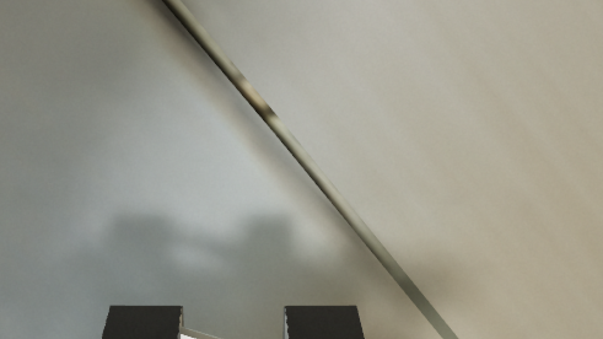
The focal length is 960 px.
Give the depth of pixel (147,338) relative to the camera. Approximately 95 mm
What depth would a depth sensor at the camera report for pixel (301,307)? Approximately 102 mm
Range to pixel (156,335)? Approximately 95 mm
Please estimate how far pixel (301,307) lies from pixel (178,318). Approximately 13 mm
